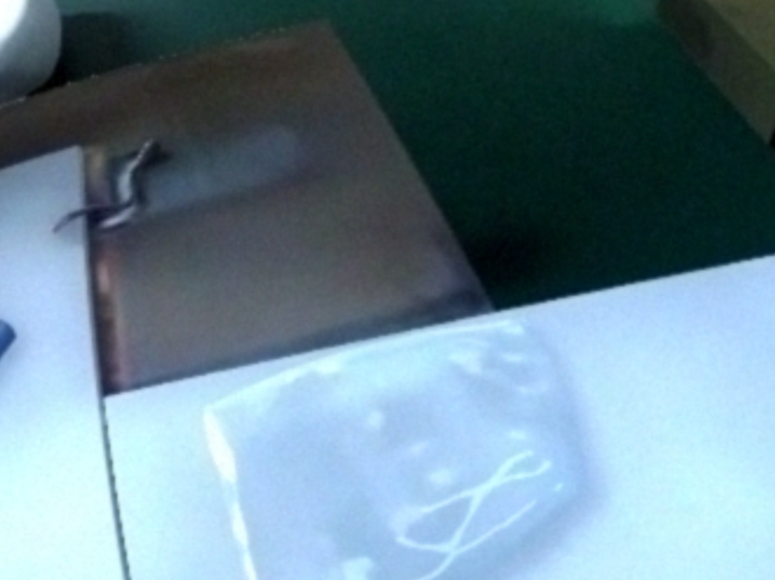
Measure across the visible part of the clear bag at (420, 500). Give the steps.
Physical size ≈ 13.4 cm
Opposite edges: (237, 546), (584, 460)
Size in pixels = √((584 - 237)² + (546 - 460)²) = 357 px
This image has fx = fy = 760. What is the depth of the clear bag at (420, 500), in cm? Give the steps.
Depth = focal length · physical size / size in pixels = 760 · 13.4 / 357 = 28.5 cm
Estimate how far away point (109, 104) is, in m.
0.43
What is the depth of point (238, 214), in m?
0.37
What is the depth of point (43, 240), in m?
0.36
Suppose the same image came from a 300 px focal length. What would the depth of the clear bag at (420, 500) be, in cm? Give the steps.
Depth = focal length · physical size / size in pixels = 300 · 13.4 / 357 = 11.3 cm
